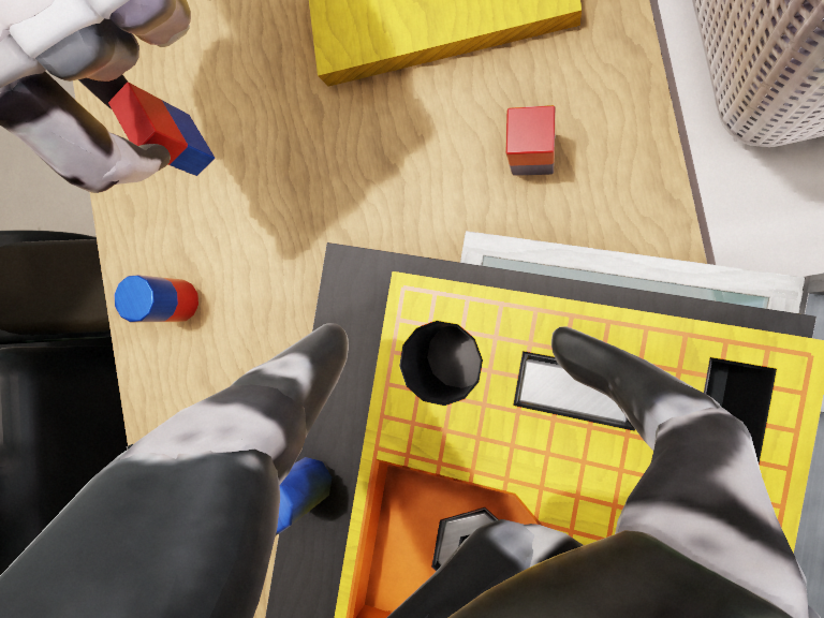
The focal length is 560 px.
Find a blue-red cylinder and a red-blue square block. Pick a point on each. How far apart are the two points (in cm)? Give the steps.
Blue-red cylinder: pixel (168, 295), depth ≈ 24.6 cm
Red-blue square block: pixel (535, 132), depth ≈ 19.8 cm
Gap across the image ≈ 16.1 cm
Depth gap = 24.6 − 19.8 = 4.8 cm
Total distance = √(gap across the image² + depth gap²) = √(16.1² + 4.8²) = 16.8 cm
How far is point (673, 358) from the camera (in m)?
0.14
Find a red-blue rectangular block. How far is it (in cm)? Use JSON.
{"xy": [141, 121], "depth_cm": 20.3}
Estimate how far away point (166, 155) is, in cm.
20.3
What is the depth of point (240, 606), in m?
0.07
